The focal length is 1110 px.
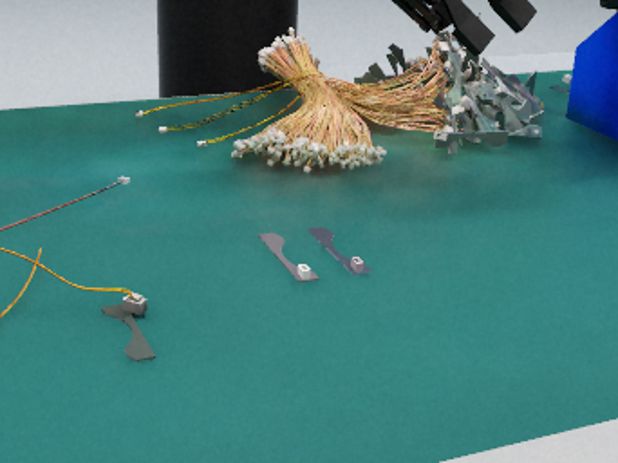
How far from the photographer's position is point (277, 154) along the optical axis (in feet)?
2.185

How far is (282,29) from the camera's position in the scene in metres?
1.021

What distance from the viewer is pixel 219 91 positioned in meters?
1.018

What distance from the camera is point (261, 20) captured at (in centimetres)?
100.0
